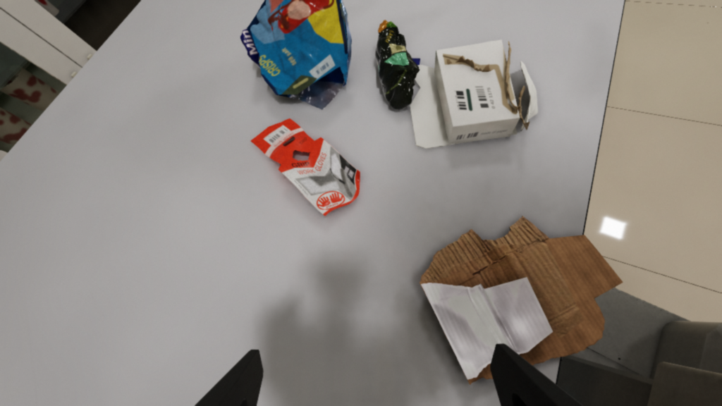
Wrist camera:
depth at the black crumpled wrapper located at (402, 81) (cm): 29.4
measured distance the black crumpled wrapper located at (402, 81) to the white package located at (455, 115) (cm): 7.2
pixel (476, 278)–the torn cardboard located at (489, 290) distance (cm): 2.0
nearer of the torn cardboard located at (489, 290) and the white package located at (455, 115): torn cardboard
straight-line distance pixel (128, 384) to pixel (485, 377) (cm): 32.2
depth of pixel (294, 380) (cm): 23.6
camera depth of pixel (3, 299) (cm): 32.7
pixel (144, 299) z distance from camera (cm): 29.1
